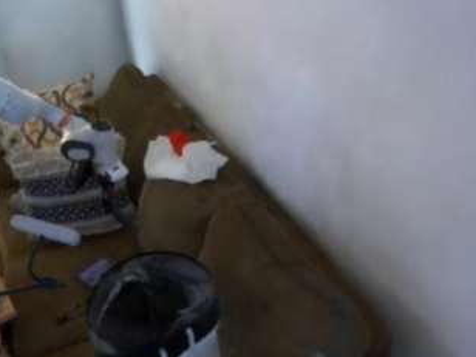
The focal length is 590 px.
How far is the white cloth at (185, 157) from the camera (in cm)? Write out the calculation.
Real size ≈ 14.7 cm
Opposite edges: (183, 180), (187, 143)
Apparent size = √((187 − 183)² + (180 − 143)²) = 37 px
Distance = focal length × real size ÷ apparent size = 590 × 14.7 ÷ 37 = 234.4 cm
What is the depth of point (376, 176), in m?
1.527
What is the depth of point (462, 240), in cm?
130.3
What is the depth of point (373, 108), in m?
1.444
